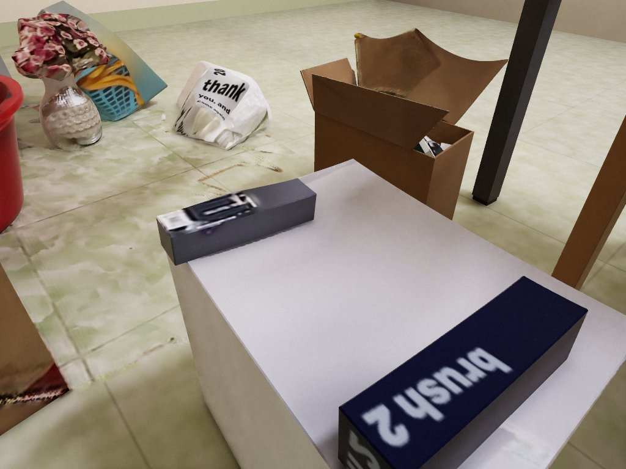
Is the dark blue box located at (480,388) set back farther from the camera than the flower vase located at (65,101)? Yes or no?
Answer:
no
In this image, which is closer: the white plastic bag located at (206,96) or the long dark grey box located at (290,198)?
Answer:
the long dark grey box
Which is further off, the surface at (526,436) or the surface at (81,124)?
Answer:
the surface at (81,124)
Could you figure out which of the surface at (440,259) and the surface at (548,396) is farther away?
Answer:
the surface at (440,259)
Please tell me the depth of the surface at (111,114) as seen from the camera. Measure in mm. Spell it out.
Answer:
one thousand three hundred two millimetres
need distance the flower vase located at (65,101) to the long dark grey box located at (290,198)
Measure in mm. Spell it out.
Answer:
one thousand four millimetres
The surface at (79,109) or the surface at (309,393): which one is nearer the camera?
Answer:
the surface at (309,393)
